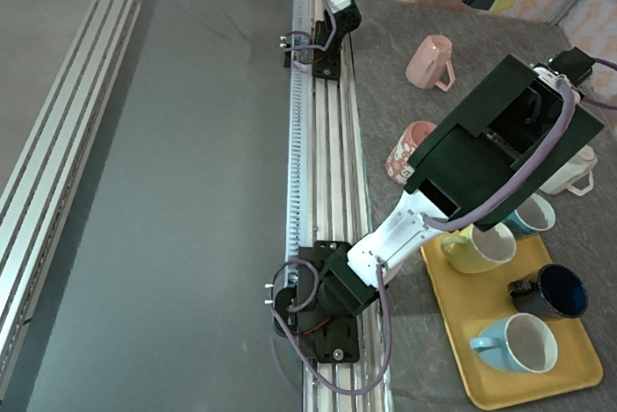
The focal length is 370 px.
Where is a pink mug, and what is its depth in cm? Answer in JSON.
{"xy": [425, 61], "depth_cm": 87.7}
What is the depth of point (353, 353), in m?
0.582
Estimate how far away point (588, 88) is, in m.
1.054
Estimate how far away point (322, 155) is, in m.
0.786
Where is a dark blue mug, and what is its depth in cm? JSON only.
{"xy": [557, 287], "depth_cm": 67.6}
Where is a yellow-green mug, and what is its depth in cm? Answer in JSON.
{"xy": [494, 254], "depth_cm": 67.2}
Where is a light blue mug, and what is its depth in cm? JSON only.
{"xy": [527, 331], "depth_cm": 60.0}
